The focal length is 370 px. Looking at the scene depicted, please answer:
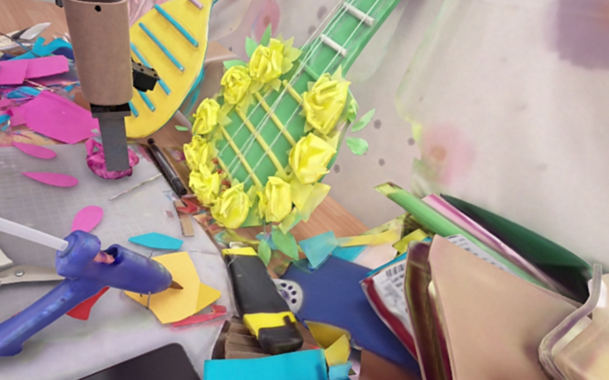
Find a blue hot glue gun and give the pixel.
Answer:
(7, 340)

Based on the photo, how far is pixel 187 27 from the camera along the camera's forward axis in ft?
1.790

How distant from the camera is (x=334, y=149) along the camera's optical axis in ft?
1.287

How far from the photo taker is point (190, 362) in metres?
0.282

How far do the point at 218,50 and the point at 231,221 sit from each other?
1.352 feet

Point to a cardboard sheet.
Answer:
(418, 325)

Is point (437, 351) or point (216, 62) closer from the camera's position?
point (437, 351)

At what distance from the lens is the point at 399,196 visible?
428 millimetres

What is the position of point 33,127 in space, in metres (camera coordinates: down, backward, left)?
(-0.091, -0.507, 0.396)

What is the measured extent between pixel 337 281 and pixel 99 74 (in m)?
0.307

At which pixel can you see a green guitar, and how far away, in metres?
(271, 114), 0.461 metres

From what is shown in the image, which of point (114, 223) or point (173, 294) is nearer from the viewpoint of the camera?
point (173, 294)

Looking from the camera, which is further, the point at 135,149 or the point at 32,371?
the point at 135,149

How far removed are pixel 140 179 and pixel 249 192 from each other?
159mm

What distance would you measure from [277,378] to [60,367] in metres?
0.161

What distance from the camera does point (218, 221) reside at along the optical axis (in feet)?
1.441

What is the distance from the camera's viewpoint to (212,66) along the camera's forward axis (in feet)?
1.785

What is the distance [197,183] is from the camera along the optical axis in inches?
18.07

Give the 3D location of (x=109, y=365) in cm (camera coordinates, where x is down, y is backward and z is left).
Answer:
(13.5, -26.8, 15.0)

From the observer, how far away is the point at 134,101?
557mm
